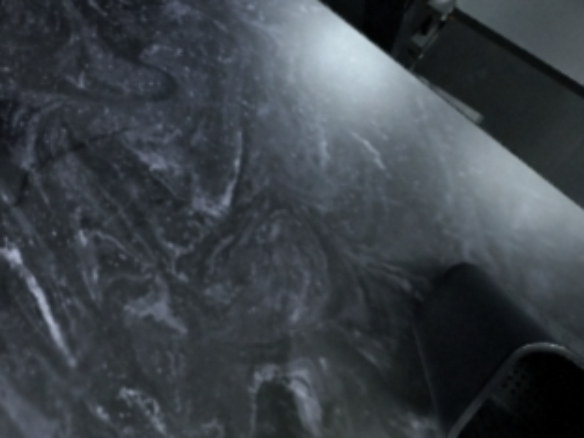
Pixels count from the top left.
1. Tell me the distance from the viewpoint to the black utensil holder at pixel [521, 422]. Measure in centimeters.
about 27.9 centimeters
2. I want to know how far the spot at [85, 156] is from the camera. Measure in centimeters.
about 29.9 centimeters
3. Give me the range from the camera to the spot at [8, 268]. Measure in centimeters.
about 31.9 centimeters
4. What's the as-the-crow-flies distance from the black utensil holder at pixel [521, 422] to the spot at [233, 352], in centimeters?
about 16.7 centimeters
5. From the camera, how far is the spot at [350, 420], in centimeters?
about 30.3 centimeters
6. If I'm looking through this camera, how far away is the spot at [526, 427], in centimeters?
about 27.9 centimeters
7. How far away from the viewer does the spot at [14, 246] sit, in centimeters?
about 31.6 centimeters
